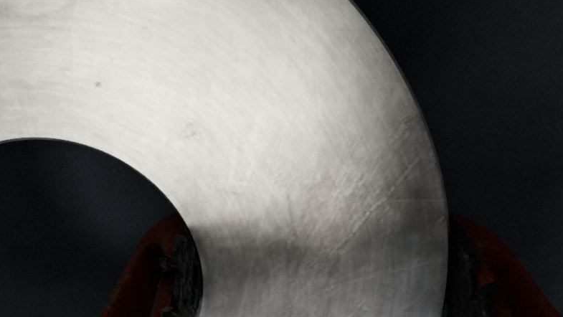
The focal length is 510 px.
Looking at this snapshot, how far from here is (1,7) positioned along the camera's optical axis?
0.077 metres

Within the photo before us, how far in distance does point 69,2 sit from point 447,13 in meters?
0.082

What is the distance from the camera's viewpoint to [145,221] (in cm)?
13.6

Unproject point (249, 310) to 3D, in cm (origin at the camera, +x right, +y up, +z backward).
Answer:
(-0.6, -2.7, -9.1)

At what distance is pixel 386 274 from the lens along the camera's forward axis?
8.8cm

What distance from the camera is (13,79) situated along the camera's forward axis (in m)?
0.080

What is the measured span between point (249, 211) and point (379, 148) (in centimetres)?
2.4

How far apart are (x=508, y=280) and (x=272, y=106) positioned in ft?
0.160

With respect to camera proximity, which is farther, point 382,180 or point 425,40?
point 425,40

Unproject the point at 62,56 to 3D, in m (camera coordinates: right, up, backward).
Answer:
(-0.034, 0.016, -0.079)

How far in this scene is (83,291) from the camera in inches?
5.62

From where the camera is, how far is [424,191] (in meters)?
0.084

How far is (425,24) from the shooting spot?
0.119 meters

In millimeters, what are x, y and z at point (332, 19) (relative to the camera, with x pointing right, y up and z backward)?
(8, 21, -76)

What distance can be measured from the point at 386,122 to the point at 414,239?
0.021 meters

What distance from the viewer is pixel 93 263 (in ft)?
0.460

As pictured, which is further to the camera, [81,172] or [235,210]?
[81,172]

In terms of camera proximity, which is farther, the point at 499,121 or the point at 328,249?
the point at 499,121

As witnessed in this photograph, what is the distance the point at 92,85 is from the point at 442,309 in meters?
0.070

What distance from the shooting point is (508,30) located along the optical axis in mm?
119
